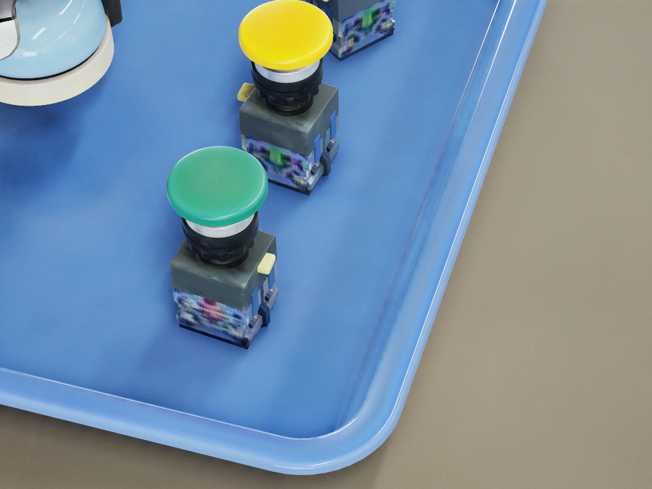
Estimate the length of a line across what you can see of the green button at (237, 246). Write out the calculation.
True size ≈ 3.8 cm
Endpoints: (178, 250), (276, 245)
Size in pixels = √((276 − 178)² + (250 − 245)²) = 98 px
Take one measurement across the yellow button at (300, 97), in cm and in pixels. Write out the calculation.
True size ≈ 4.2 cm
Endpoints: (237, 98), (338, 97)
Size in pixels = √((338 − 237)² + (98 − 97)²) = 101 px
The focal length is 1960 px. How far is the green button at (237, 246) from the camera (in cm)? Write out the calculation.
Depth = focal length × true size / size in pixels = 1960 × 3.8 / 98 = 76.0 cm
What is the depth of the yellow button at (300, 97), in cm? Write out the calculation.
Depth = focal length × true size / size in pixels = 1960 × 4.2 / 101 = 81.5 cm
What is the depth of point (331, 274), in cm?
79.6
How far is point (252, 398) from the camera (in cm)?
75.5
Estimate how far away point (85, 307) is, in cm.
78.7
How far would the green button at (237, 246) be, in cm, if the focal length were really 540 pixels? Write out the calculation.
Depth = focal length × true size / size in pixels = 540 × 3.8 / 98 = 20.9 cm
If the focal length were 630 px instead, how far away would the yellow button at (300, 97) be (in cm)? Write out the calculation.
Depth = focal length × true size / size in pixels = 630 × 4.2 / 101 = 26.2 cm
